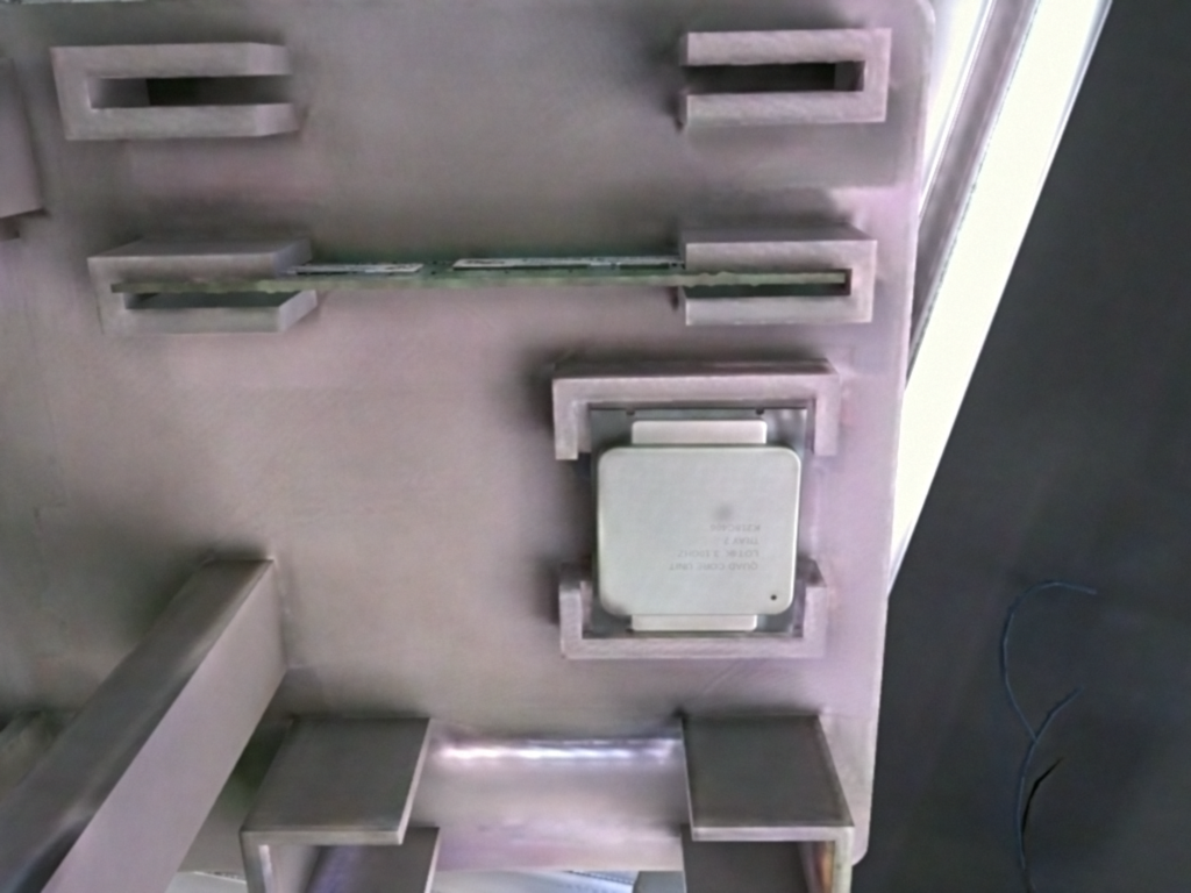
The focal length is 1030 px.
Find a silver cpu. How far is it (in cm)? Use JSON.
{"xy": [662, 499], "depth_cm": 21.6}
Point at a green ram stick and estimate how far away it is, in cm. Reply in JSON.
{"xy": [378, 277], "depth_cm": 19.3}
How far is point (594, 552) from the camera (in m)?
0.225
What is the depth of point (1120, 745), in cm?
123.8
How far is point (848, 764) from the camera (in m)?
0.255
